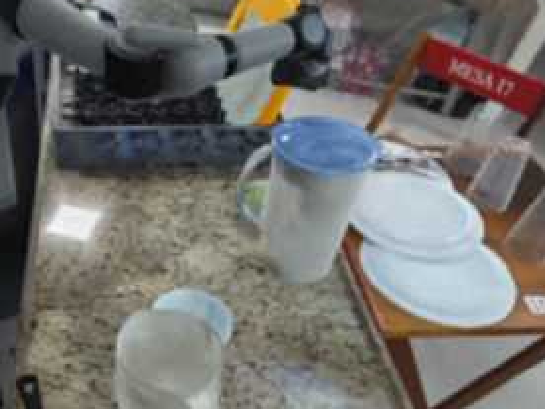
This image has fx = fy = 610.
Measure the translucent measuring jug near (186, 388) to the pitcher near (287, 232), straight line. ~0.32 metres
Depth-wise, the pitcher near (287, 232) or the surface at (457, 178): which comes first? the pitcher near (287, 232)
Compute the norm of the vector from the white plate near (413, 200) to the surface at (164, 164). ~0.51 metres
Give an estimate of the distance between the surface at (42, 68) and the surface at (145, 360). ~1.57 metres
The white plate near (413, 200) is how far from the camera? ~1.31 metres
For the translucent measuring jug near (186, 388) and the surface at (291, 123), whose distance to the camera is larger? the surface at (291, 123)
